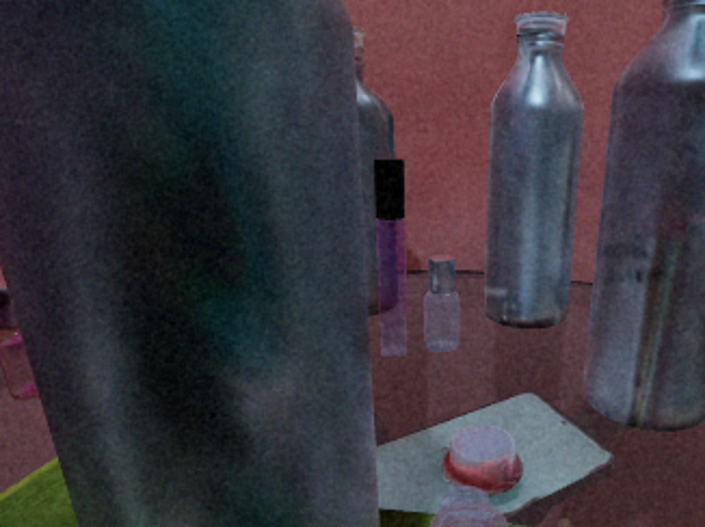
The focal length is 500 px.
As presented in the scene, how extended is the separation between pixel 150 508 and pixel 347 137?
0.074 metres

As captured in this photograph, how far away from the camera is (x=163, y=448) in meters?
0.090

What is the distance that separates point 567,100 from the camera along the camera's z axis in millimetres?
305

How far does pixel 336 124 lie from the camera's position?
0.092m

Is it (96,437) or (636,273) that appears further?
(636,273)

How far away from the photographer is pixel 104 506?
3.84 inches

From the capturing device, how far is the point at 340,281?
3.85 inches

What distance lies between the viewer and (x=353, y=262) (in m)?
0.102

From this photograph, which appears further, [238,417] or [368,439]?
[368,439]

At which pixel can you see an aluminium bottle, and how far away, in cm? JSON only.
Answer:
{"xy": [223, 96], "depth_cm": 7.9}

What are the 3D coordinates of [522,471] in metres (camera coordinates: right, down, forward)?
(0.074, 0.090, 0.195)

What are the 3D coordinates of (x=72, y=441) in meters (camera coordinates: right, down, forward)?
(-0.045, 0.031, 0.097)

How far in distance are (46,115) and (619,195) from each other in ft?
0.669

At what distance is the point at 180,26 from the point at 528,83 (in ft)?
0.938

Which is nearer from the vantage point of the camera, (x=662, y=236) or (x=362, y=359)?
(x=362, y=359)

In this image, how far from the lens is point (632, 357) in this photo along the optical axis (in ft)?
0.684

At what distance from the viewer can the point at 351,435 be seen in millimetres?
106

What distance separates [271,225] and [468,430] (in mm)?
161
